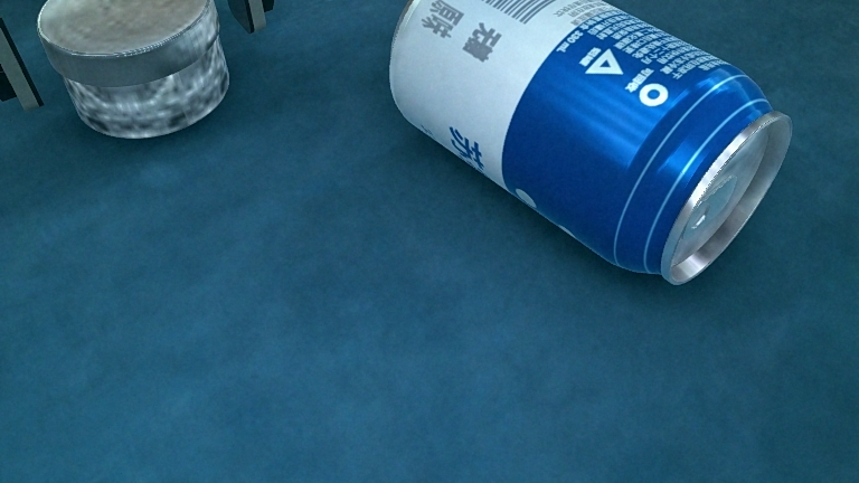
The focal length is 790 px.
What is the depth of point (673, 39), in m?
0.218
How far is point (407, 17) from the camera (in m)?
0.243
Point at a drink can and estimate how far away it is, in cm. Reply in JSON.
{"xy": [633, 190], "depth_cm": 20.1}
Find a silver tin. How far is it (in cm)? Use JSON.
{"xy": [186, 86], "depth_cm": 28.2}
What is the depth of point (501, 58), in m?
0.223
